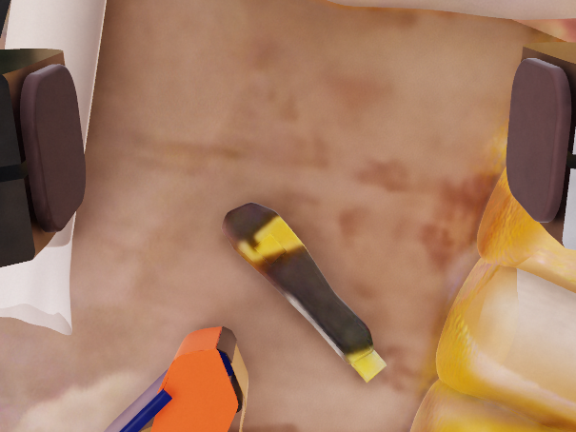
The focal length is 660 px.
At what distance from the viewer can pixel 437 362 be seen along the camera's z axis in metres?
0.410

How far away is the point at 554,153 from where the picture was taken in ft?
0.381

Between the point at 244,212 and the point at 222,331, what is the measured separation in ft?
0.250

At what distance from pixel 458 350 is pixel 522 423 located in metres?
0.052

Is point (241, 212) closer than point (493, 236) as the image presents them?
No

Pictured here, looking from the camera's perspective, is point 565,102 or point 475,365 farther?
point 475,365

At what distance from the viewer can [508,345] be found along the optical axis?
1.113 feet

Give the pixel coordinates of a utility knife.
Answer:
[269, 246]

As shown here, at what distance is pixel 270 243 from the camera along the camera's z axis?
41.1 centimetres

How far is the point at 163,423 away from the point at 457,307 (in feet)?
0.620

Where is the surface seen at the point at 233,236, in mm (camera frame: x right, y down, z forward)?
(-34, 13, 414)

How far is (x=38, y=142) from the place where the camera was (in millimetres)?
117

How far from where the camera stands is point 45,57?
0.436ft

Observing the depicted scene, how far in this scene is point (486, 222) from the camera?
402mm

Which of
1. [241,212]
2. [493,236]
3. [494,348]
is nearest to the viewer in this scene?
[494,348]

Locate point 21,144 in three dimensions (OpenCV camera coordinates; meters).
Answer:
(-0.046, -0.012, 0.115)

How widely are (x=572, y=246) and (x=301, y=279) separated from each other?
30.2cm

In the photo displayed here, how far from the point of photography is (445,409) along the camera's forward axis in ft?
1.232
